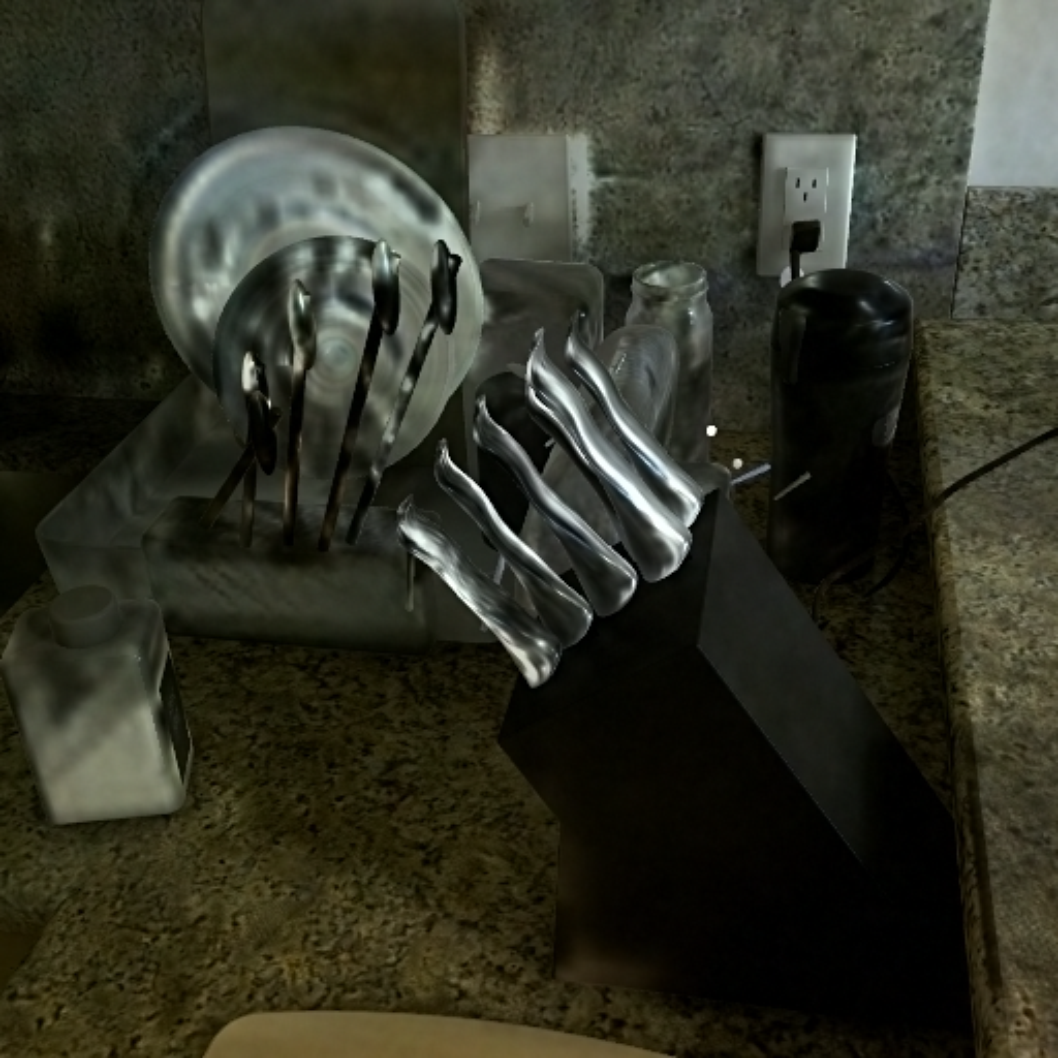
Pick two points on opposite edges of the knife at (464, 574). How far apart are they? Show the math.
Physical size ≈ 10.5 cm
Edge pixels: (401, 505), (553, 672)
Size in the image = √((553 − 401)² + (672 − 505)²) = 226 px
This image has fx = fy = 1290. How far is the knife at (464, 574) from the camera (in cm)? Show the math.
Distance from the camera = focal length × physical size ÷ size in the image = 1290 × 10.5 ÷ 226 = 59.9 cm
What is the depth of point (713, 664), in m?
0.533
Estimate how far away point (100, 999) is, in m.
0.657
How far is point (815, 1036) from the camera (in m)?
0.619
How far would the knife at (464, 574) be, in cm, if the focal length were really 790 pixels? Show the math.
Distance from the camera = focal length × physical size ÷ size in the image = 790 × 10.5 ÷ 226 = 36.7 cm
